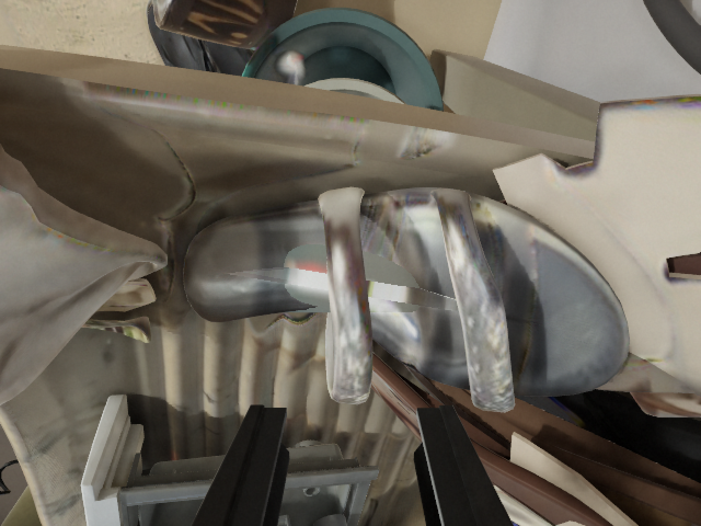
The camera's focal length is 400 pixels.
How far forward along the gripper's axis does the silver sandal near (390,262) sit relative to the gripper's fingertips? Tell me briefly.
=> Still 7.3 cm.
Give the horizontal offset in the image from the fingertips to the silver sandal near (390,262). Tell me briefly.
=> 1.9 cm right, roughly.
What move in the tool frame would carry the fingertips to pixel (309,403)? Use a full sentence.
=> It's 3.5 cm left, 11.9 cm down and 16.5 cm forward in the gripper's frame.
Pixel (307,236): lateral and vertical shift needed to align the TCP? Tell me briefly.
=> I'd say 2.3 cm left and 4.5 cm up.
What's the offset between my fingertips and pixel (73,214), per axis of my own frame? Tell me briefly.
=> Looks like 10.9 cm left, 6.6 cm up and 4.4 cm forward.
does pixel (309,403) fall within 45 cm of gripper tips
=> Yes.
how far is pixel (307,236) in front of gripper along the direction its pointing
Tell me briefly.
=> Approx. 9.1 cm.
